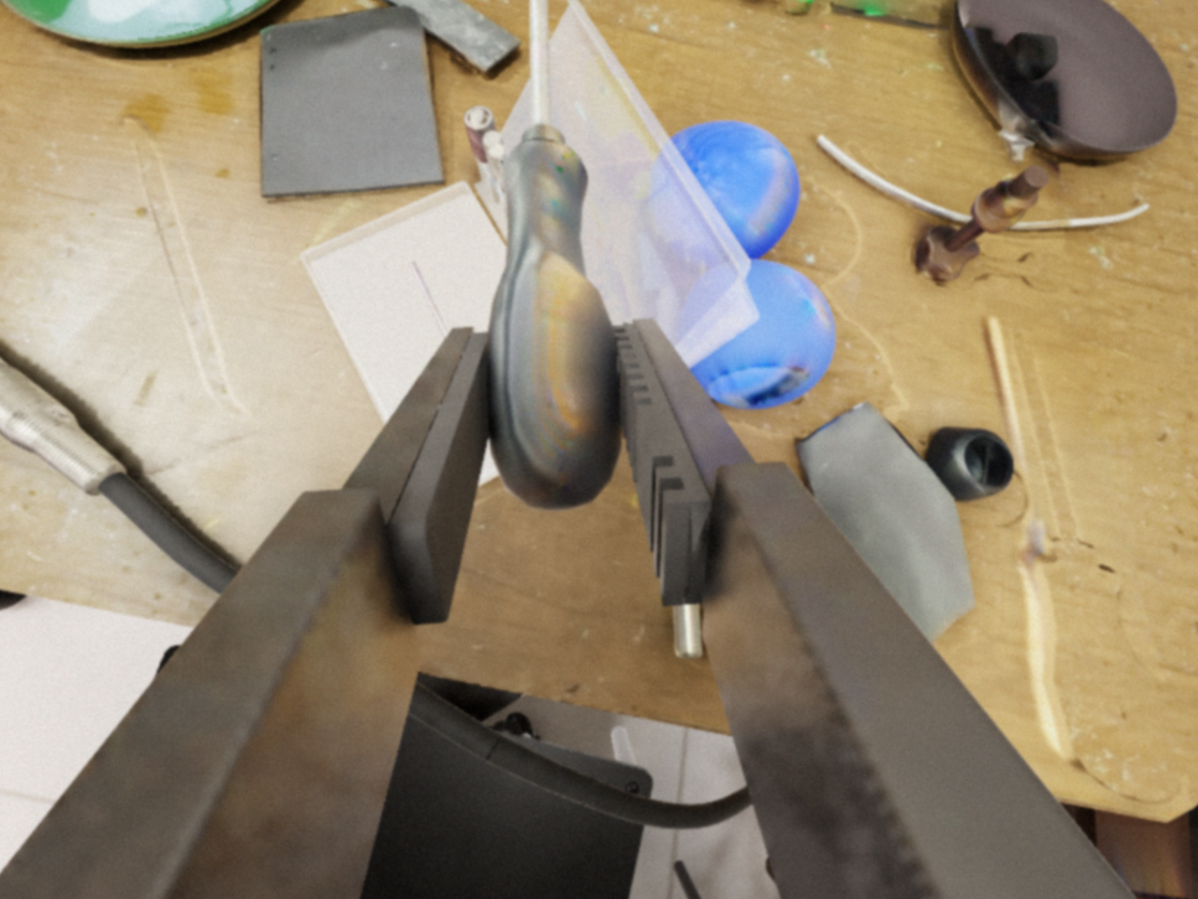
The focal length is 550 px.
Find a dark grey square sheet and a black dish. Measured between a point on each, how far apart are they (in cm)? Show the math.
Dark grey square sheet: pixel (371, 118), depth ~ 19.7 cm
Black dish: pixel (1101, 115), depth ~ 21.6 cm
Difference in the image plane ~ 28.0 cm
Depth difference = 21.6 - 19.7 = 1.9 cm
Distance = sqrt(difference in the image plane**2 + depth difference**2) = sqrt(28.0**2 + 1.9**2) = 28.1 cm
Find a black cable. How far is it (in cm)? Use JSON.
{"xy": [477, 741], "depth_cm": 15.2}
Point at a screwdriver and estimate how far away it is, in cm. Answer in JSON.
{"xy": [565, 335], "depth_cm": 8.0}
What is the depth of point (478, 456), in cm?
7.3
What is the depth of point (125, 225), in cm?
19.0
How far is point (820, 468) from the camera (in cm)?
17.9
